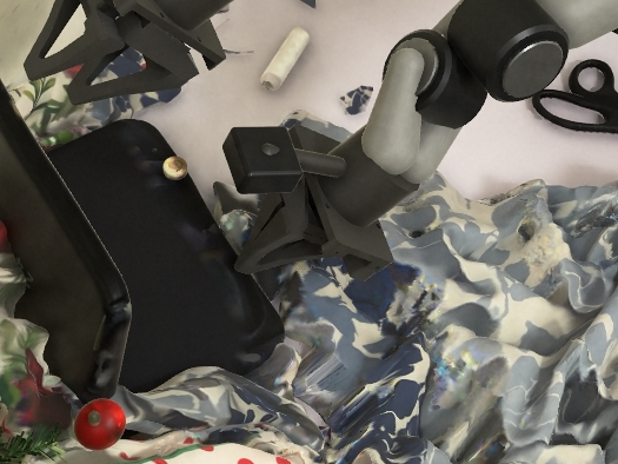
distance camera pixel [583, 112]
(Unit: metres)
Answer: 1.62 m
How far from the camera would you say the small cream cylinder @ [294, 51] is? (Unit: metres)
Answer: 1.62 m
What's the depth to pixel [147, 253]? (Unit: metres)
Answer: 1.52 m
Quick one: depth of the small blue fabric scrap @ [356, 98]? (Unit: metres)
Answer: 1.62 m
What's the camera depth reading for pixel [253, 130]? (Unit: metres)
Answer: 1.38 m
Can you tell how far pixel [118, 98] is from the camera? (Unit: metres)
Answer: 1.60 m
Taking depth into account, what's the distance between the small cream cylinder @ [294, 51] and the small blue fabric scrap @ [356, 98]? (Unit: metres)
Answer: 0.06 m
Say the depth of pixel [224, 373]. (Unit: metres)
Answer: 1.46 m
